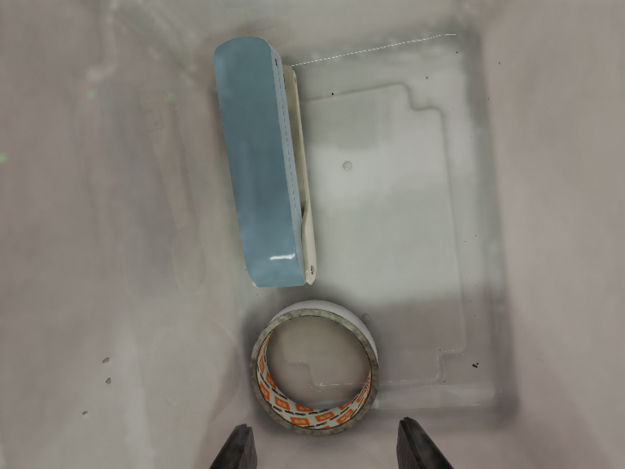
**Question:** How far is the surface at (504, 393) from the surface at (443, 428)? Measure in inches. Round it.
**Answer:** 2 in

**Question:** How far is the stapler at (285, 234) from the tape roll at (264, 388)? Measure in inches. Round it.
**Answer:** 5 in

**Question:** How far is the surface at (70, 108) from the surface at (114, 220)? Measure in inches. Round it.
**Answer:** 2 in

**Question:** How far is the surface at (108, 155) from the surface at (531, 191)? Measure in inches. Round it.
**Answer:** 8 in

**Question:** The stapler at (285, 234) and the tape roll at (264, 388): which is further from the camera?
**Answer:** the tape roll

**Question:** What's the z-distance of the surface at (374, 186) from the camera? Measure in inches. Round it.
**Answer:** 10 in

